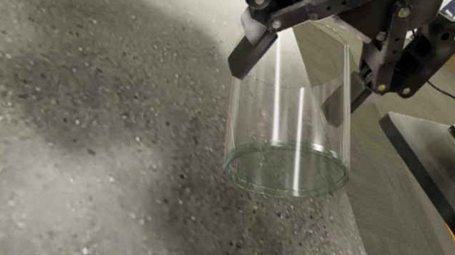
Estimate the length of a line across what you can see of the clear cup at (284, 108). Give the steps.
Actual span ≈ 7.4 cm
Edges: (228, 108), (350, 109)
Span in the image = sqrt((350 - 228)^2 + (109 - 108)^2) = 122 px
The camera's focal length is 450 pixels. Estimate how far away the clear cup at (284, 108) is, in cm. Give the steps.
Distance from the camera = focal length * actual span / span in the image = 450 * 7.4 / 122 = 27.3 cm
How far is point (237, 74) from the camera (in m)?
0.276
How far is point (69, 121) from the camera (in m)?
0.266
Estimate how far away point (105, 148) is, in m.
0.270
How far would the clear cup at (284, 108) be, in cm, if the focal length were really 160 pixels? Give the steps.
Distance from the camera = focal length * actual span / span in the image = 160 * 7.4 / 122 = 9.7 cm
